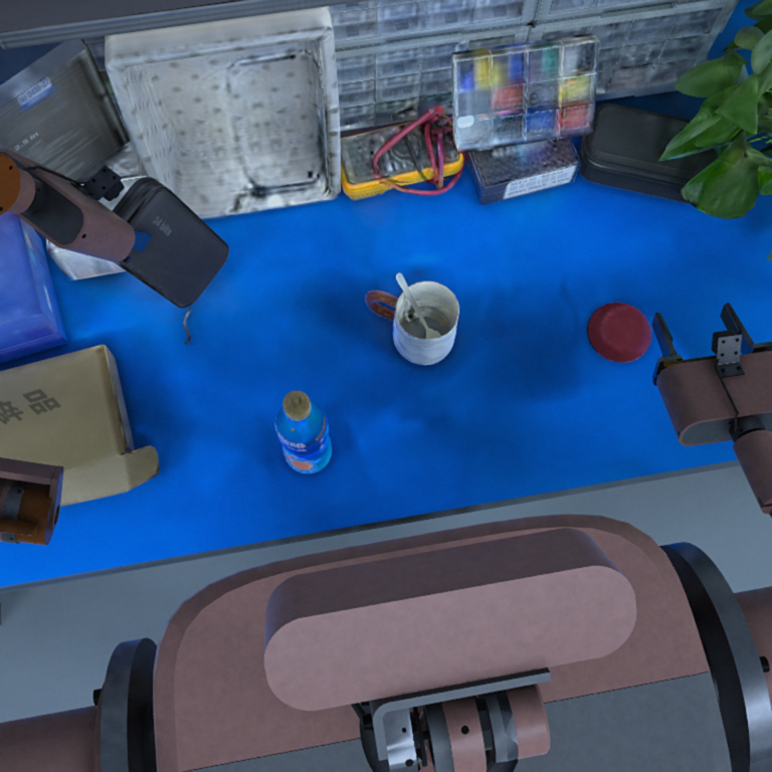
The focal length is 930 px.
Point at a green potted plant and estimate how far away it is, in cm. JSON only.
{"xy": [719, 182], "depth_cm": 120.7}
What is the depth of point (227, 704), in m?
0.515
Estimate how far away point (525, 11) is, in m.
1.158
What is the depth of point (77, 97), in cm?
111.0
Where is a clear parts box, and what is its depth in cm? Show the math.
Location: (489, 86)
Endpoints: (452, 103), (596, 83)
Span in pixels = sqrt((596 - 452)^2 + (103 - 83)^2) = 145 px
Physical span: about 19.7 cm
Distance from the camera = focal length * physical span / span in pixels = 930 * 19.7 / 145 = 126.4 cm
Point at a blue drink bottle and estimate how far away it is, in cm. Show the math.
Location: (305, 452)
Endpoints: (281, 443), (328, 431)
Span in pixels = sqrt((328 - 281)^2 + (443 - 431)^2) = 49 px
Physical span: about 5.6 cm
Distance from the camera = focal length * physical span / span in pixels = 930 * 5.6 / 49 = 106.3 cm
